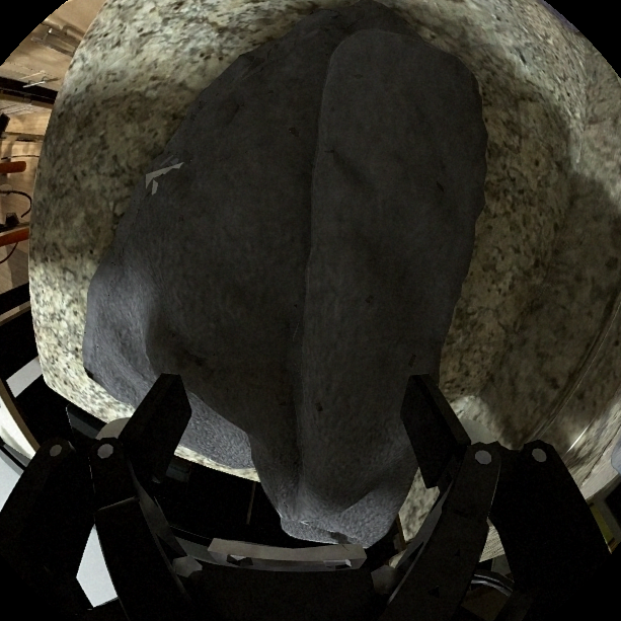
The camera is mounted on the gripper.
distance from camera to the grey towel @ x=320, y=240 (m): 0.106
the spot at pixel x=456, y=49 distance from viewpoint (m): 0.109
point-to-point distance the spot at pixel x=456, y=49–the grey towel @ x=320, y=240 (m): 0.193
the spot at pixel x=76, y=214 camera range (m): 0.151
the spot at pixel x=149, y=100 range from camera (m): 0.125
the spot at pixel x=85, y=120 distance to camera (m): 0.122
